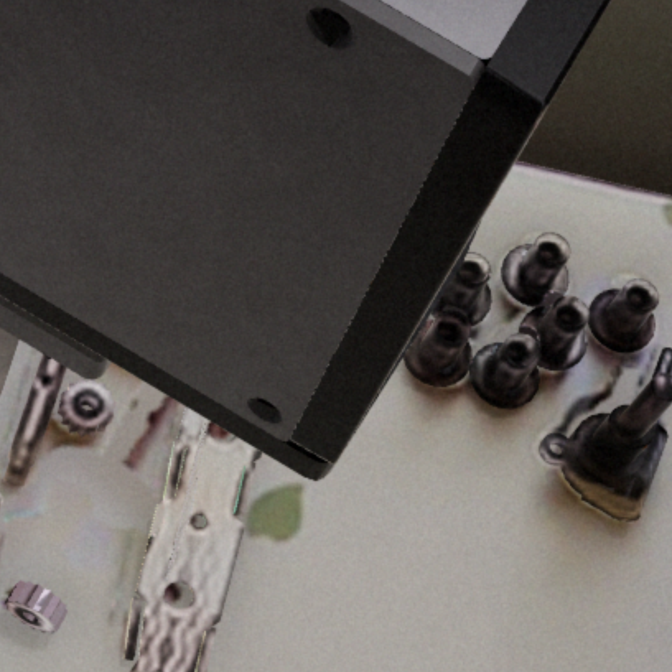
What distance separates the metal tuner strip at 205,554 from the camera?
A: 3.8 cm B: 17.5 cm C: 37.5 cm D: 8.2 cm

C

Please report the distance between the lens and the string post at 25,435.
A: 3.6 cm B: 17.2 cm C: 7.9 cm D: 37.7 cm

D

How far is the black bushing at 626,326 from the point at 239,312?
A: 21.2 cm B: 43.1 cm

A

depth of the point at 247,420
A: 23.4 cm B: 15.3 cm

A

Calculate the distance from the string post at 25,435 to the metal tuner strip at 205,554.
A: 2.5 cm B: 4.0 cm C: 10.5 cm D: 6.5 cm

B

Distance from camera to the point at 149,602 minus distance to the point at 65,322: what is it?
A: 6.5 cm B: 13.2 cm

B

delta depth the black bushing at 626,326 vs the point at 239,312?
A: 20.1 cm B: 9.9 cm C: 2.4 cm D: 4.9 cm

A

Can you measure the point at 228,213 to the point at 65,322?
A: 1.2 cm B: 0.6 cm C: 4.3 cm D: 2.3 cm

C

